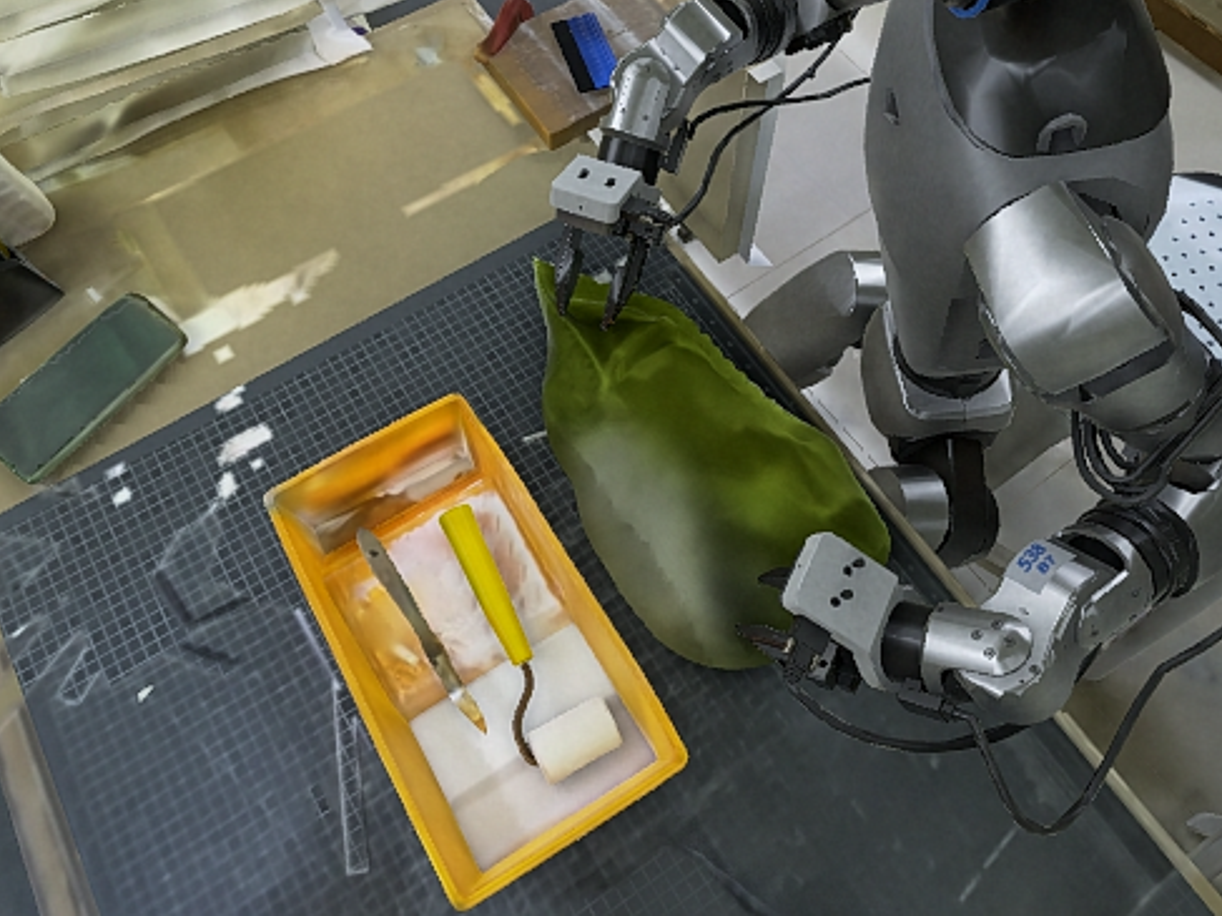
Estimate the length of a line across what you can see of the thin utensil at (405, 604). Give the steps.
Real span ≈ 17.0 cm
Opposite edges: (358, 528), (486, 734)
Span in the image = sqrt((486 - 358)^2 + (734 - 528)^2) = 243 px
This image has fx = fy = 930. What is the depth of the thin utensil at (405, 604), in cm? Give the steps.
Depth = focal length * real span / span in the image = 930 * 17.0 / 243 = 65.1 cm
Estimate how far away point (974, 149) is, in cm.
47.9
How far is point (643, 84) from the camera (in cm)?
66.4
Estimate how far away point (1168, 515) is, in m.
0.522
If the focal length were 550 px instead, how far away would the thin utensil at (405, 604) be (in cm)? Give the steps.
Depth = focal length * real span / span in the image = 550 * 17.0 / 243 = 38.5 cm
